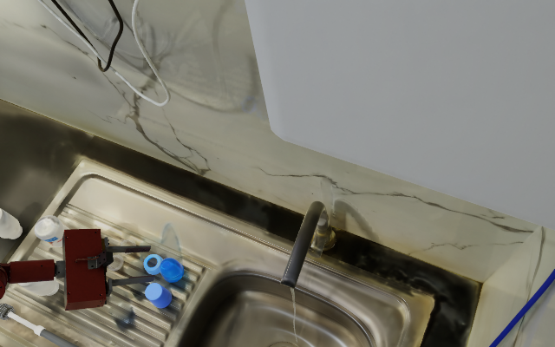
width of the blue translucent dome cap at [169, 273] in scene	45 mm
the blue translucent dome cap at [169, 273] distance from the white printed bottle at [46, 231]	292 mm
closest between the metal tap at [313, 227] and the blue ring collar at [159, 259]	The metal tap
